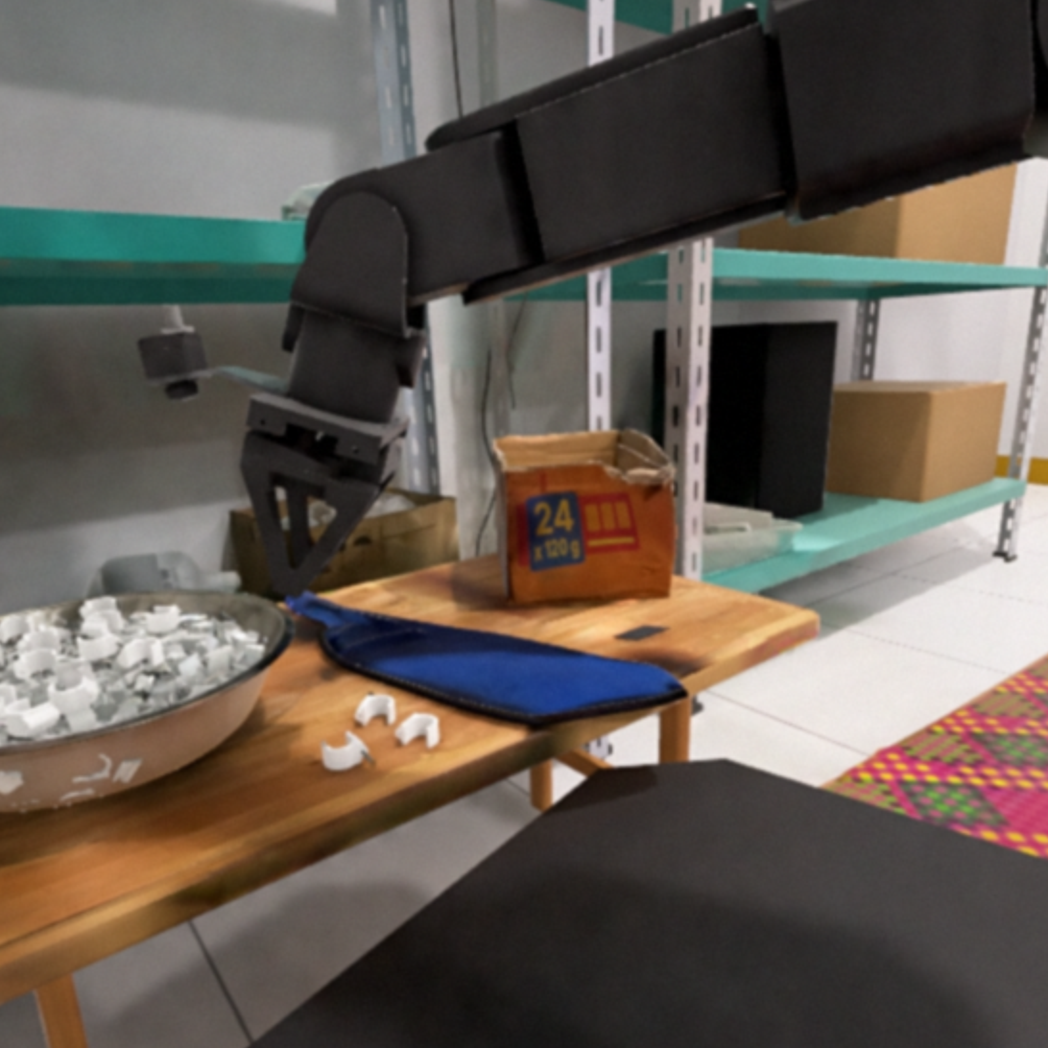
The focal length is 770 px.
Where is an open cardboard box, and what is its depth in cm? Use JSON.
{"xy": [599, 482], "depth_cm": 64.2}
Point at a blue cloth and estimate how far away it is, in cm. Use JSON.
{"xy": [559, 693], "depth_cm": 47.9}
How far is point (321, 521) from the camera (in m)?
1.10
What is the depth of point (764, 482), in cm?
137.8
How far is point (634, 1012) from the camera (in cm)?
32.5
